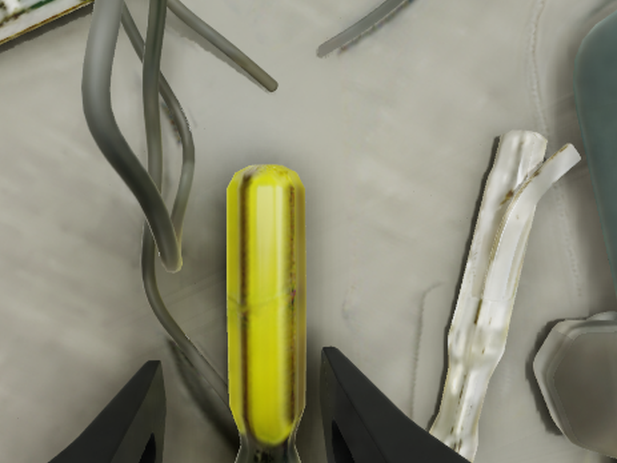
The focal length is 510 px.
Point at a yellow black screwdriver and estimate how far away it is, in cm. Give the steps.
Location: (253, 295)
Endpoints: (230, 408), (304, 408)
Size in the image = 304 - 230 = 74 px
Physical size ~ 1.8 cm
Distance = focal length * physical size / size in the image = 510 * 1.8 / 74 = 12.4 cm
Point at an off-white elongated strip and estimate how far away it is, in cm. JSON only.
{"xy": [521, 175], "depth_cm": 12.7}
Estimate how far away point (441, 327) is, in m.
0.140
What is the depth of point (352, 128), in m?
0.136
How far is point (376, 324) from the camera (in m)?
0.140
